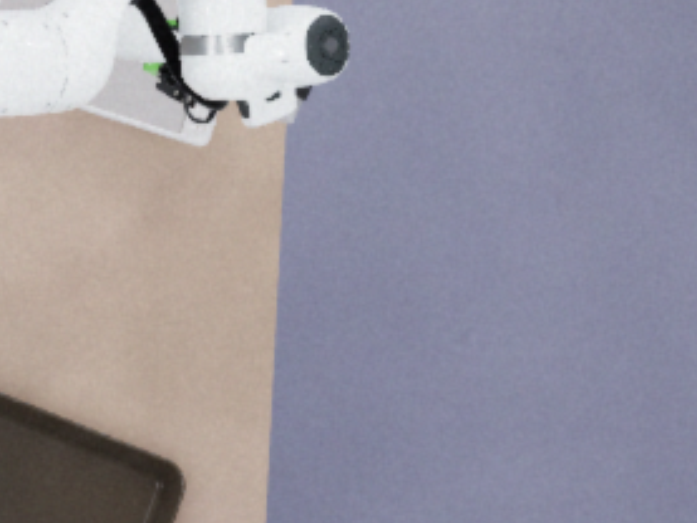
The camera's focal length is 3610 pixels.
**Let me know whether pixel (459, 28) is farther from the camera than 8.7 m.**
No

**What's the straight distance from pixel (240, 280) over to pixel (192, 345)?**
0.10 m

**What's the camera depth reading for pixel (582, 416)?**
5.37 m

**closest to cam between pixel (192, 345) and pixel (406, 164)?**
Pixel (192, 345)

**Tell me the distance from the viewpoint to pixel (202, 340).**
4.25 m

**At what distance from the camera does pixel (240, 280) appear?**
4.27 m

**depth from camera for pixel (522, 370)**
5.34 m

